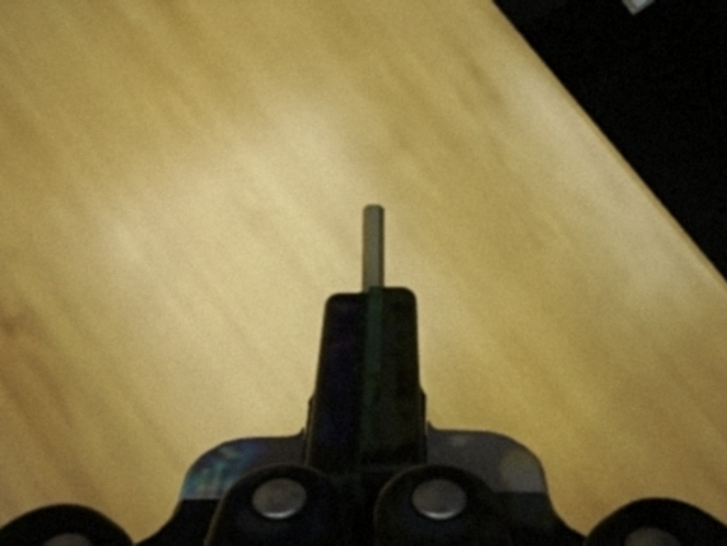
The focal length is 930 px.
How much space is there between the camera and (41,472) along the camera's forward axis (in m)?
0.197

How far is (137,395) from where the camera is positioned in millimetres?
199

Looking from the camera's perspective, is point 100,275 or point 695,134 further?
point 695,134

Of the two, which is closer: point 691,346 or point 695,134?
point 691,346

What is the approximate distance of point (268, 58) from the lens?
0.691ft

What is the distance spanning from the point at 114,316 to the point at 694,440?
126mm

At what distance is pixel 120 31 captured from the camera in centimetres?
21.3

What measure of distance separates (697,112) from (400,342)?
893 mm

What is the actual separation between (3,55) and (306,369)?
0.099 meters

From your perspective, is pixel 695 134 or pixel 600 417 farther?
pixel 695 134

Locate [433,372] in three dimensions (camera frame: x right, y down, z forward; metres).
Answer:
(0.015, 0.021, 0.197)

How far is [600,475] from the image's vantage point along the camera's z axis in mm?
192

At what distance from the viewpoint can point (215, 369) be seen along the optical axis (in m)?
0.199

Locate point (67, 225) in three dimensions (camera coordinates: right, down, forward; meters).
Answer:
(-0.065, -0.010, 0.206)

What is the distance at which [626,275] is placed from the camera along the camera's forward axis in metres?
0.199

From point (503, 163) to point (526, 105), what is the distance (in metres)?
0.014

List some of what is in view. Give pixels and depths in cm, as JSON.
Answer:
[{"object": "hex key", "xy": [374, 229], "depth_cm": 14.2}]

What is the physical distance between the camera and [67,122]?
0.690ft
